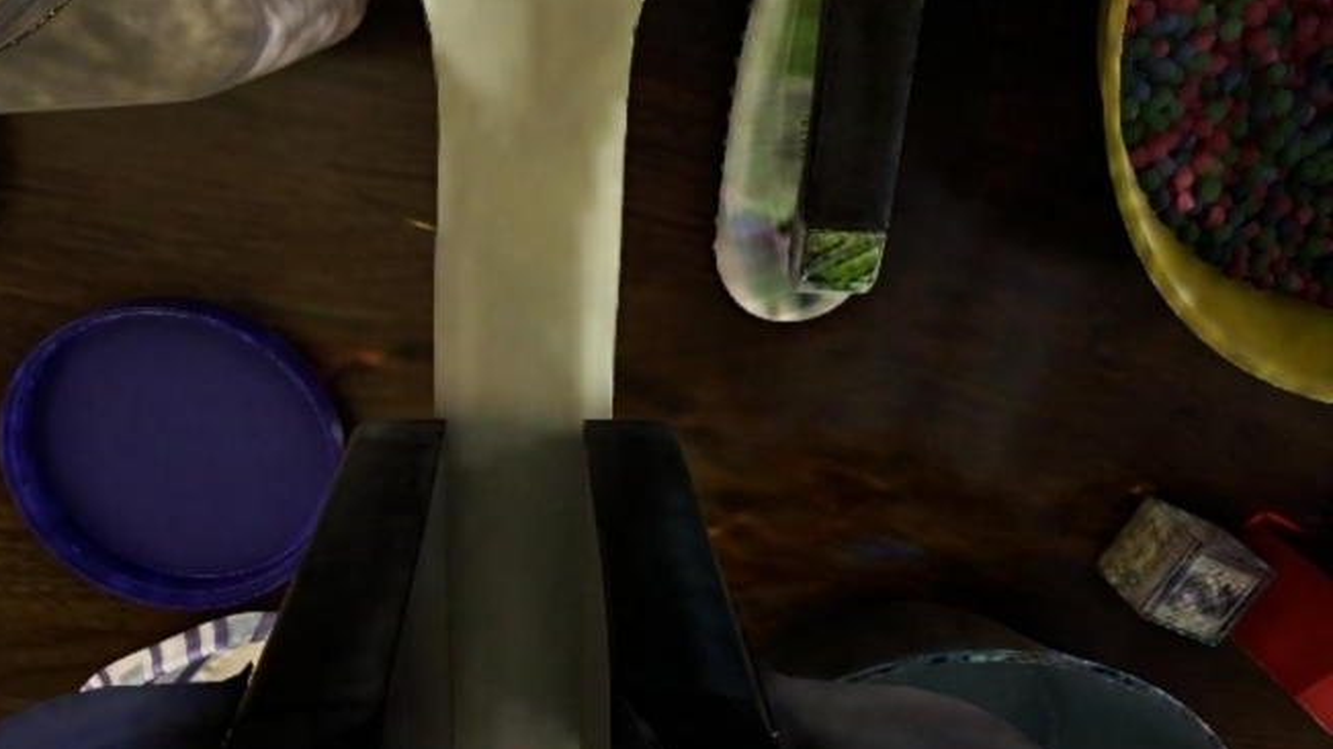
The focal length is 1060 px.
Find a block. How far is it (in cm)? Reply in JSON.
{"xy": [1151, 565], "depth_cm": 30.8}
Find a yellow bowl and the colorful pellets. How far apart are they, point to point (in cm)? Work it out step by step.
Yellow bowl: pixel (1305, 346), depth ~ 24.6 cm
Colorful pellets: pixel (1205, 168), depth ~ 24.5 cm
Gap across the image ~ 4.8 cm
Depth gap = 24.6 - 24.5 = 0.1 cm
Total distance = sqrt(gap across the image**2 + depth gap**2) = sqrt(4.8**2 + 0.1**2) = 4.8 cm
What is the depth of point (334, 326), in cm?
29.7
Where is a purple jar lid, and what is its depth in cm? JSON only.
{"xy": [187, 494], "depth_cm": 31.6}
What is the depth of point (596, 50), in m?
0.072
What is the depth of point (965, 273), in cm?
29.2
